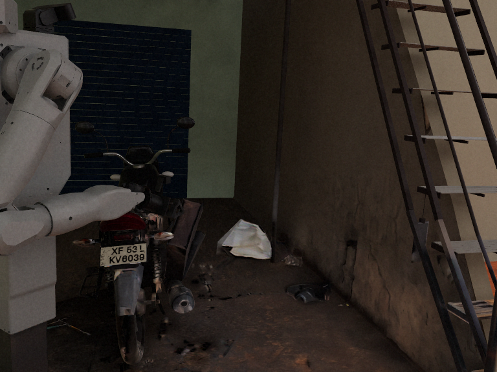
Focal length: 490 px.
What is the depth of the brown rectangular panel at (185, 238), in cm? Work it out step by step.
True size ≈ 43.3 cm
Edge pixels: (171, 278), (199, 202)
Size in the image = √((199 - 171)² + (278 - 202)²) = 81 px
Distance = focal length · true size / size in the image = 490 · 43.3 / 81 = 261.9 cm
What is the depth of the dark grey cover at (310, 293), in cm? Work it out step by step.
True size ≈ 25.2 cm
Edge pixels: (290, 293), (325, 293)
Size in the image = 325 - 290 = 35 px
Distance = focal length · true size / size in the image = 490 · 25.2 / 35 = 352.8 cm
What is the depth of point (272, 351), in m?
2.73
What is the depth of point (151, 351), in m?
2.68
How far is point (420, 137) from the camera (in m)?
2.30
